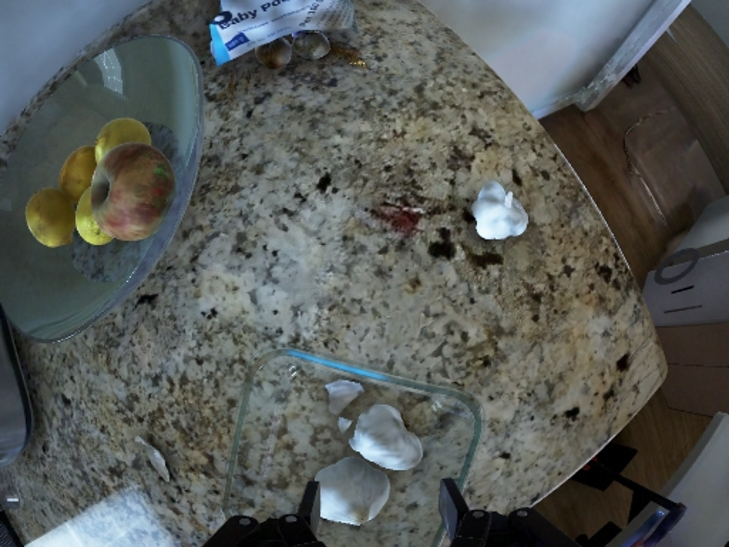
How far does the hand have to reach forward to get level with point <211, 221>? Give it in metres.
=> 0.101 meters
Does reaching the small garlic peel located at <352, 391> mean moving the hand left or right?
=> left
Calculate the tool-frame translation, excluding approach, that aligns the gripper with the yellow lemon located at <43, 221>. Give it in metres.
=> 0.314 meters to the left and 0.175 meters up
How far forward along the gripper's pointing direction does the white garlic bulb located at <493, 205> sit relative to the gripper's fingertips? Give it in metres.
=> 0.063 meters
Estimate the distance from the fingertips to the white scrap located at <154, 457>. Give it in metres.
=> 0.239 meters
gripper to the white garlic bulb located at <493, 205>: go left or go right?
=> right
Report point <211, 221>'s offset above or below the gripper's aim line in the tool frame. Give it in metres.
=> 0.183 meters up
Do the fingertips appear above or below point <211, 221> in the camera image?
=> below
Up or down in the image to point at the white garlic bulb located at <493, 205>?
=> up
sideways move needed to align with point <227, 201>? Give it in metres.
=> 0.136 meters to the left
